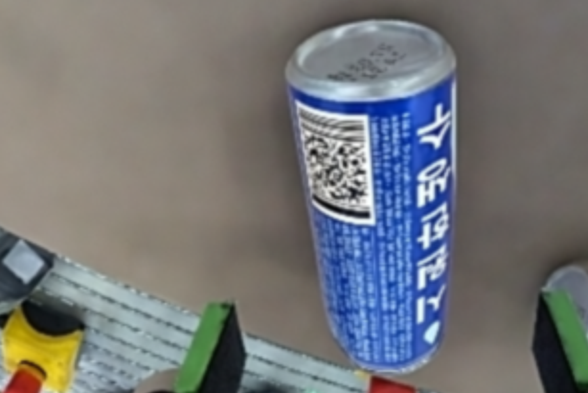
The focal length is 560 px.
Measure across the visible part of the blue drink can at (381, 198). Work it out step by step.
True size ≈ 4.8 cm
Edges: (306, 198), (453, 198)
Size in the image = 453 - 306 = 147 px
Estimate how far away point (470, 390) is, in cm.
32.1
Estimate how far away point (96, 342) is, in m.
0.50
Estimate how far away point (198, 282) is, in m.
0.27
